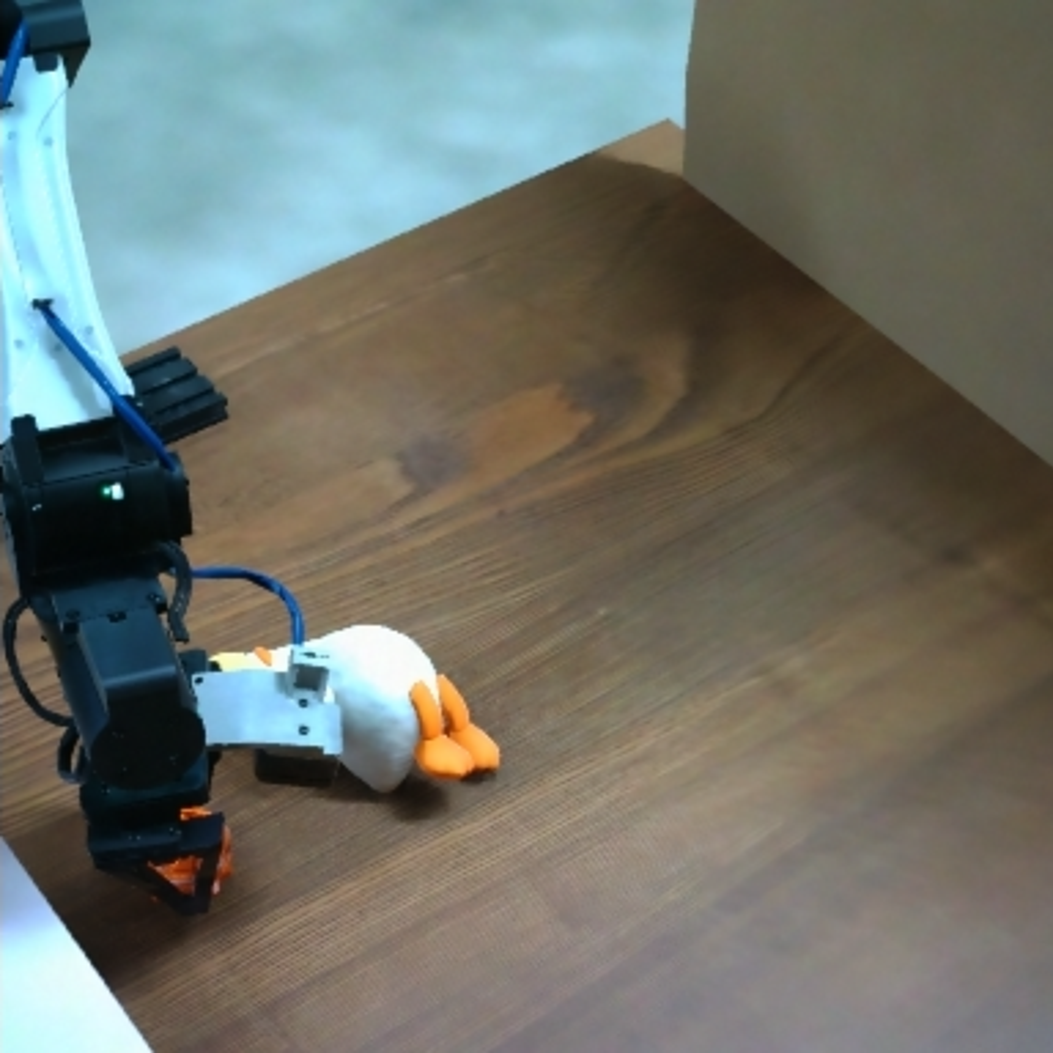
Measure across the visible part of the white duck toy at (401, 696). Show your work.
Actual span: about 8.5 cm
Edges: (379, 625), (424, 770)
Span in pixels = sqrt((424 - 379)^2 + (770 - 625)^2) = 152 px
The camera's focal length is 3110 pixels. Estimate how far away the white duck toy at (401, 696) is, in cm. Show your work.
Distance from the camera = focal length * actual span / span in pixels = 3110 * 8.5 / 152 = 173.9 cm
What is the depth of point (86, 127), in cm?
339.8
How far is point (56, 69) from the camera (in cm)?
148.8
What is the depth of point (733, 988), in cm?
164.3
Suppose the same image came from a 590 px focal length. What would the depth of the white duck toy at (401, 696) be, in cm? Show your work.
Distance from the camera = focal length * actual span / span in pixels = 590 * 8.5 / 152 = 33.0 cm
